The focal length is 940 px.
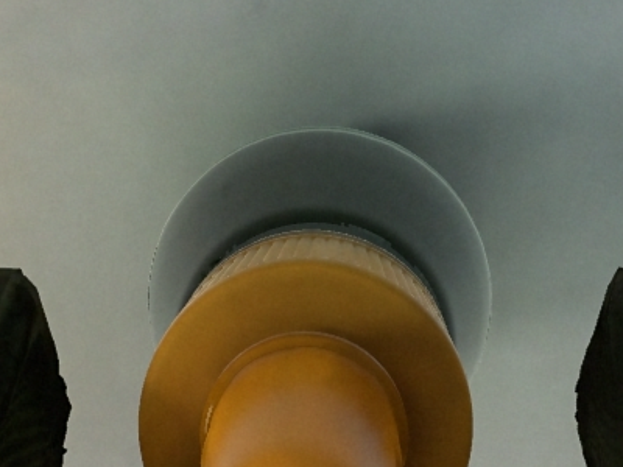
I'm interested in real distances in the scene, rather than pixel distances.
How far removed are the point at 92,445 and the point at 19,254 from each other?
52 mm

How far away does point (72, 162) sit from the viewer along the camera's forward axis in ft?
0.78

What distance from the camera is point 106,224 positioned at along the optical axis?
23.9cm

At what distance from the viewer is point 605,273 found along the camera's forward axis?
0.776 feet

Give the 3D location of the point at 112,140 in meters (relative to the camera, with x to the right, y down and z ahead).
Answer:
(-0.050, -0.023, 0.237)

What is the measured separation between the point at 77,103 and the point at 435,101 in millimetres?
90

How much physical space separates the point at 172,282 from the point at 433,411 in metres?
0.05

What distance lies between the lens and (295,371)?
2.90 inches

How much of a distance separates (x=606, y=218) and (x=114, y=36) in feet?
0.43

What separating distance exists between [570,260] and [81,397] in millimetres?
129

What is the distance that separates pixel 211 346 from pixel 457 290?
0.159 ft

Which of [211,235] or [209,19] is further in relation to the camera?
[209,19]

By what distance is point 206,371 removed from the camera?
83mm

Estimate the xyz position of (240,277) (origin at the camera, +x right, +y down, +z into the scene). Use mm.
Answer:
(-6, 4, 82)

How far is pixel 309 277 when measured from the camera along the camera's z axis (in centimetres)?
8.2

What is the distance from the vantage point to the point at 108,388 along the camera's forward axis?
0.24 m

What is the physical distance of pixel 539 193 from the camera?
0.23m

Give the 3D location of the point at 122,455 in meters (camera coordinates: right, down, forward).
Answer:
(-0.048, 0.056, 0.244)

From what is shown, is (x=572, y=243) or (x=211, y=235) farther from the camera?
(x=572, y=243)

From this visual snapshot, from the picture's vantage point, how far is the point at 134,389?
242 millimetres
